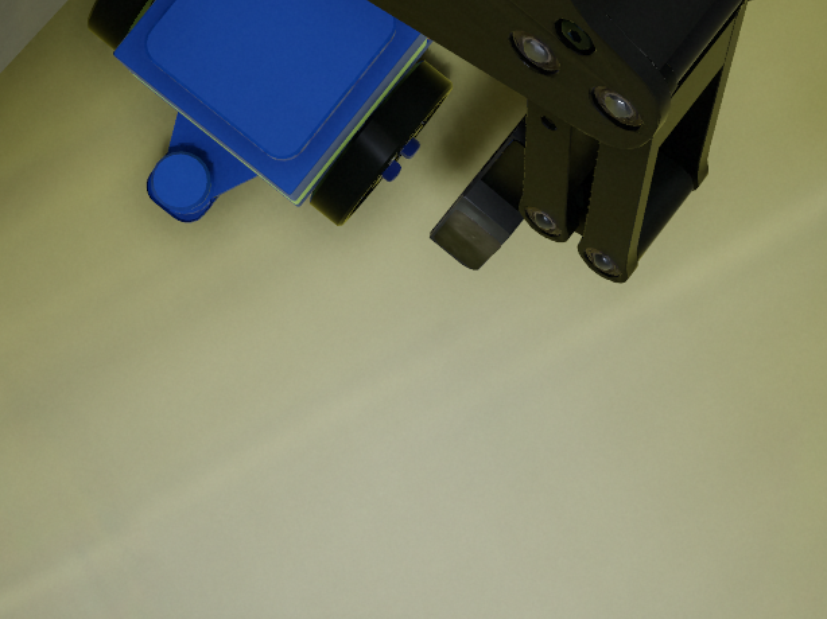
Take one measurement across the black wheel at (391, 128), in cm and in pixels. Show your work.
Real span: about 2.6 cm
Opposite edges: (323, 214), (437, 71)
Span in pixels = sqrt((437 - 323)^2 + (214 - 71)^2) = 183 px
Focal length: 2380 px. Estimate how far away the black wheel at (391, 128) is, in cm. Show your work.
Distance = focal length * real span / span in pixels = 2380 * 2.6 / 183 = 33.8 cm
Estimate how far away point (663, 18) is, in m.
0.236
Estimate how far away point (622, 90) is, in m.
0.238
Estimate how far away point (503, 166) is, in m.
0.284
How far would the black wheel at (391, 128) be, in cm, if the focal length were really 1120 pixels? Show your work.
Distance = focal length * real span / span in pixels = 1120 * 2.6 / 183 = 15.9 cm
